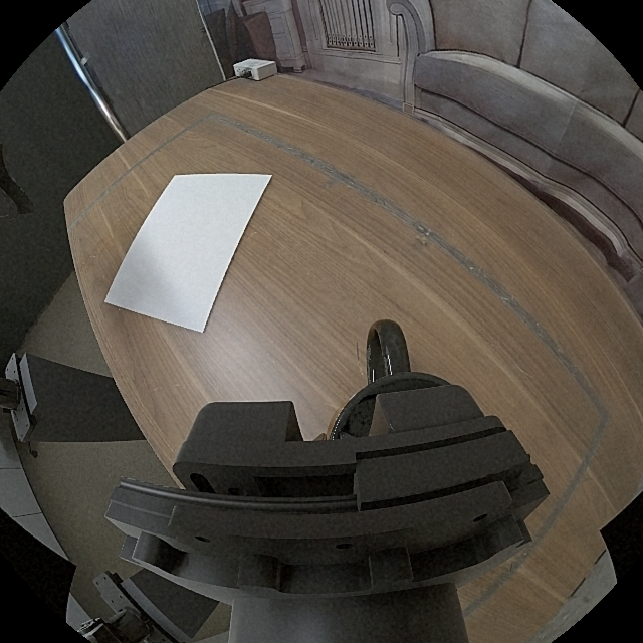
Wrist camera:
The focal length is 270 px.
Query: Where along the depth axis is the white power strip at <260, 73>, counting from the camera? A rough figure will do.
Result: 54 cm
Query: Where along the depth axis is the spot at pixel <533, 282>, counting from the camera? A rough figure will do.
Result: 32 cm
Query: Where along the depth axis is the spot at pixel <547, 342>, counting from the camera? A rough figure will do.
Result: 29 cm
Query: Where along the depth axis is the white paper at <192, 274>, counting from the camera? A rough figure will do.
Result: 35 cm
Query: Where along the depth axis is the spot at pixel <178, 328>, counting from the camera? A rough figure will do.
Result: 33 cm
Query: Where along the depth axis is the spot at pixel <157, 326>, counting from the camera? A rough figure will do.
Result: 33 cm
